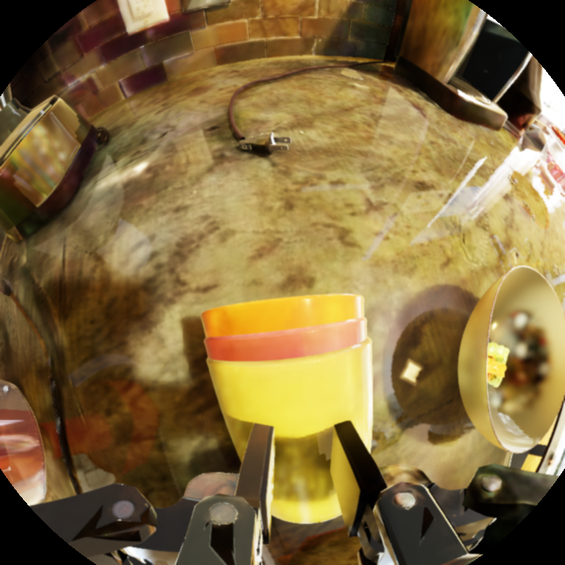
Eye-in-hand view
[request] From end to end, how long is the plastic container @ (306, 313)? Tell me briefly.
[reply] Probably 2.5 inches.
